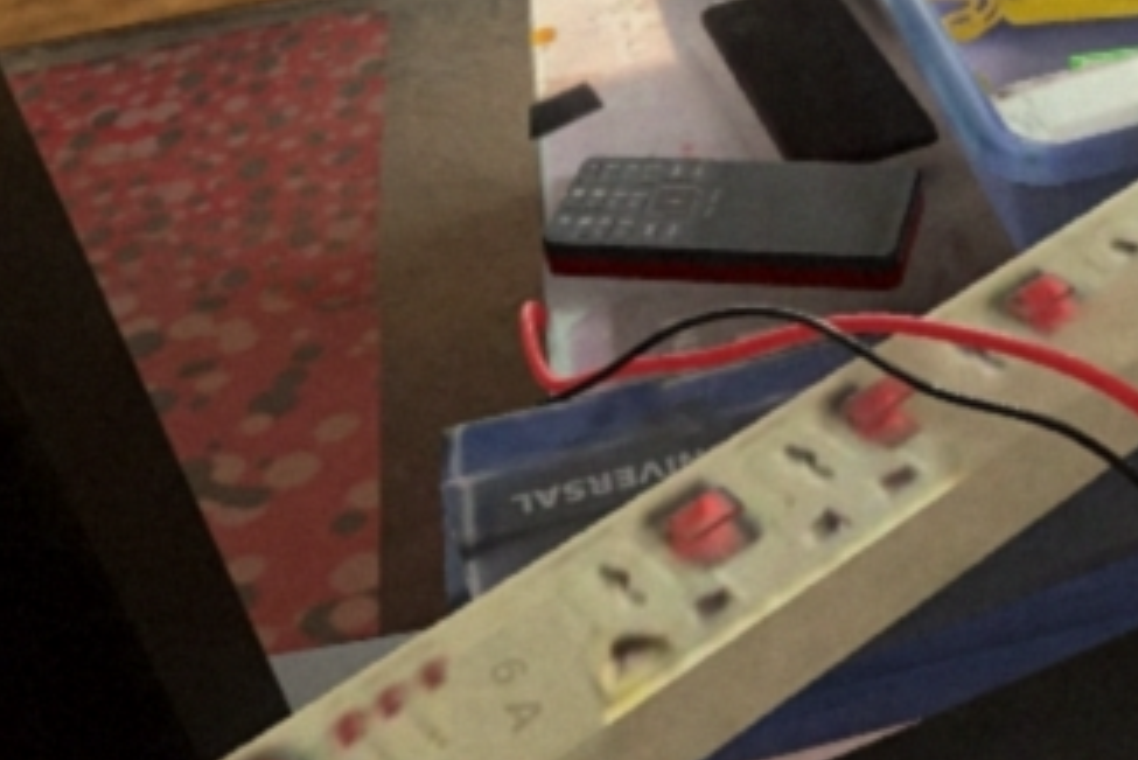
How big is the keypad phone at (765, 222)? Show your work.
Actual size ≈ 11.4 cm
Edges: (556, 213), (917, 229)
Size in the image = √((917 - 556)² + (229 - 213)²) = 361 px
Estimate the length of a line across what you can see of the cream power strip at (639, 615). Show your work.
Actual size ≈ 5.5 cm
Edges: (580, 532), (728, 739)
Size in the image = √((728 - 580)² + (739 - 532)²) = 254 px
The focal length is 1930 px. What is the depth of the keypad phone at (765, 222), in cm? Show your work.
Distance = focal length · actual size / size in the image = 1930 · 11.4 / 361 = 60.9 cm
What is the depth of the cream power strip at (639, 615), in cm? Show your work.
Distance = focal length · actual size / size in the image = 1930 · 5.5 / 254 = 41.8 cm
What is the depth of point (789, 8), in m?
0.700
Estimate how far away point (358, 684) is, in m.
0.399
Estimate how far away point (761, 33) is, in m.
0.689
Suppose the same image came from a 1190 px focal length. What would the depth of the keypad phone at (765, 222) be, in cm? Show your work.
Distance = focal length · actual size / size in the image = 1190 · 11.4 / 361 = 37.6 cm
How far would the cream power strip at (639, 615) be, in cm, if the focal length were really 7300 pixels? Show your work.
Distance = focal length · actual size / size in the image = 7300 · 5.5 / 254 = 158.1 cm
